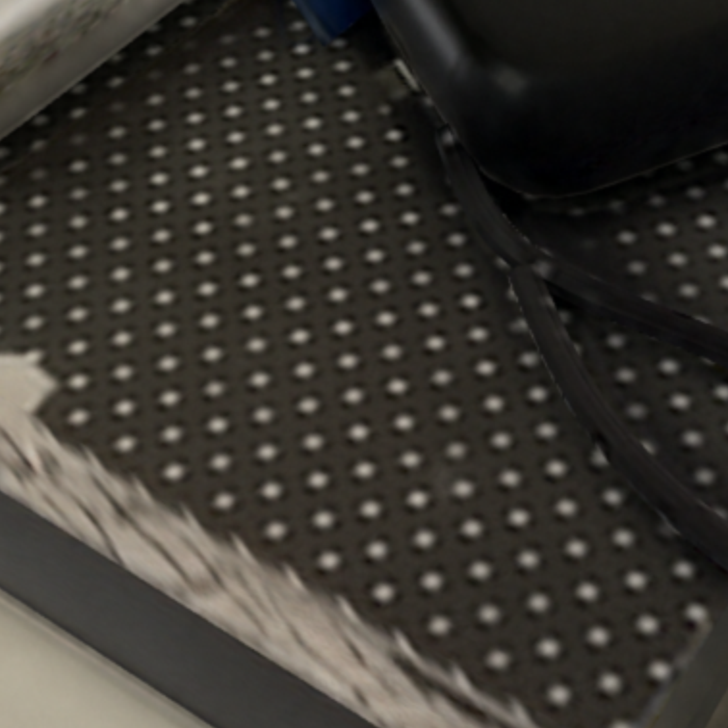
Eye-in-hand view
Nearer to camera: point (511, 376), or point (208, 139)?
point (511, 376)
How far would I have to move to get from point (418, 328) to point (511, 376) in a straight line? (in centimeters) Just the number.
1.3
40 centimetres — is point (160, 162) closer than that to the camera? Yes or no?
Yes
